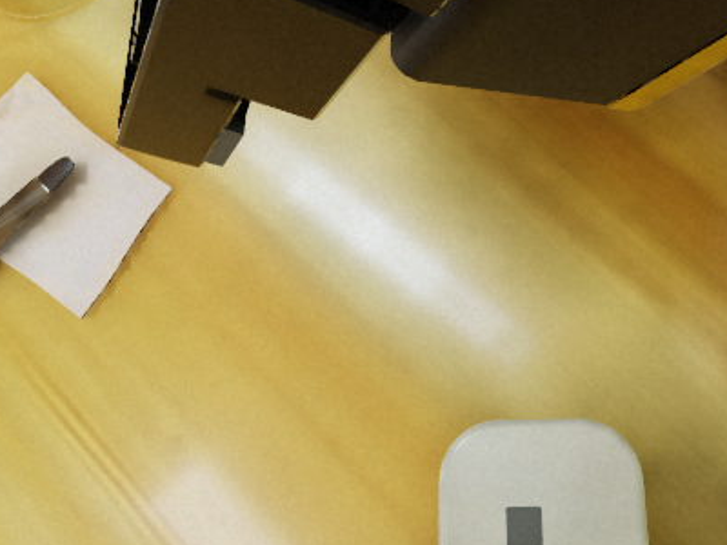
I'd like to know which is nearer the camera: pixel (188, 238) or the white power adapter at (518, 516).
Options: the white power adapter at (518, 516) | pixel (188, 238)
the white power adapter at (518, 516)
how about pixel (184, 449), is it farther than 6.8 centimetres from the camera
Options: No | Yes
Yes
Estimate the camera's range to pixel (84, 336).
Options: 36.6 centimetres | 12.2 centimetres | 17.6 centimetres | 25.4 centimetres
17.6 centimetres
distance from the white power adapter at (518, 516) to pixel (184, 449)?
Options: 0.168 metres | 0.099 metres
0.099 metres
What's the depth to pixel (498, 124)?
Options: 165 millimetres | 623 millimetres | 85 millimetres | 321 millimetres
165 millimetres
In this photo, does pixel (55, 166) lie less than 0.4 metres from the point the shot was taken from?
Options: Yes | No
Yes
